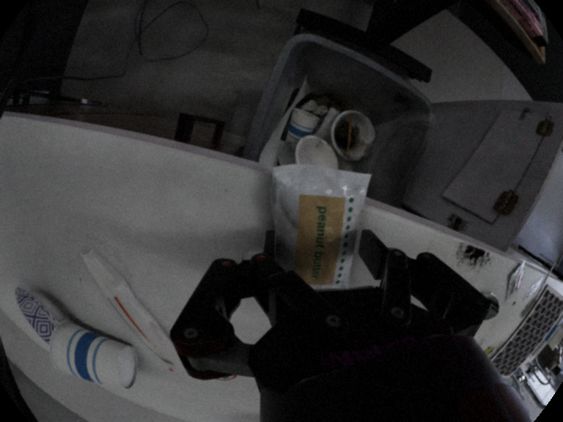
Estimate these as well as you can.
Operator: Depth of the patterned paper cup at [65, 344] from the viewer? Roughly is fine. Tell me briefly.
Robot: It's about 16 centimetres away.
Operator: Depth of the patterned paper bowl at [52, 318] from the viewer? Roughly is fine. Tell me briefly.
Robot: It's about 17 centimetres away.
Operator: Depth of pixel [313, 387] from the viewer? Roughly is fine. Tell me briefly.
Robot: It's about 4 centimetres away.
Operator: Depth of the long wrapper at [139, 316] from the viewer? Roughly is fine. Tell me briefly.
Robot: It's about 19 centimetres away.
